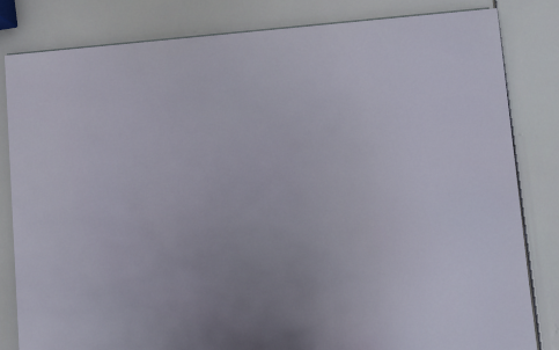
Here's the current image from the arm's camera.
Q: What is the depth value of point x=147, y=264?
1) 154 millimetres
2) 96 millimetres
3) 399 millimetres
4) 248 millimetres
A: 1
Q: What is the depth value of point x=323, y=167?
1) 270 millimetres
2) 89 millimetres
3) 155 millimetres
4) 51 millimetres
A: 3
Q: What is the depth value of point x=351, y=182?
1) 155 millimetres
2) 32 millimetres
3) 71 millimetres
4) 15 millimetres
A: 1
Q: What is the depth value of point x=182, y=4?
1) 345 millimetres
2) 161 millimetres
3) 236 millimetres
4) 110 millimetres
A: 2
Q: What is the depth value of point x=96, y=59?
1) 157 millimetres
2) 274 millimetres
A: 1
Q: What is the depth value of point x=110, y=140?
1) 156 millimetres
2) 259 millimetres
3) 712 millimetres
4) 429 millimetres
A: 1
